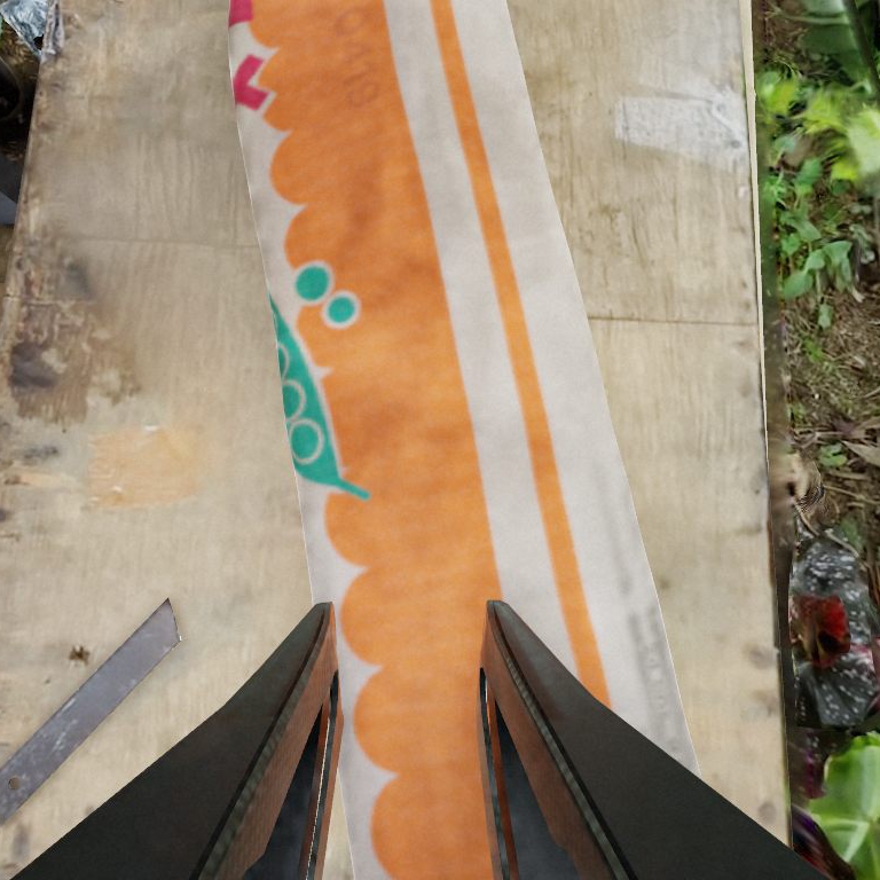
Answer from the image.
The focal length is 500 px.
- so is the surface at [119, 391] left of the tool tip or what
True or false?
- true
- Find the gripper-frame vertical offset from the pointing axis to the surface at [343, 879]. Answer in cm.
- 18.4cm down
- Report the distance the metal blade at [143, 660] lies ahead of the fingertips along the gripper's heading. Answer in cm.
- roughly 9.4cm
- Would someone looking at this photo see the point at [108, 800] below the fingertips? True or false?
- true
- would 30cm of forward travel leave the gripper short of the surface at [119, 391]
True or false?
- false
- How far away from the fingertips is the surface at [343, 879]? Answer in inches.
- roughly 7.6in
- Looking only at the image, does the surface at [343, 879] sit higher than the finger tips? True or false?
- false
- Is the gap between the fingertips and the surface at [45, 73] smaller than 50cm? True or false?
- true
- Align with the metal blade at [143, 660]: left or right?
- left
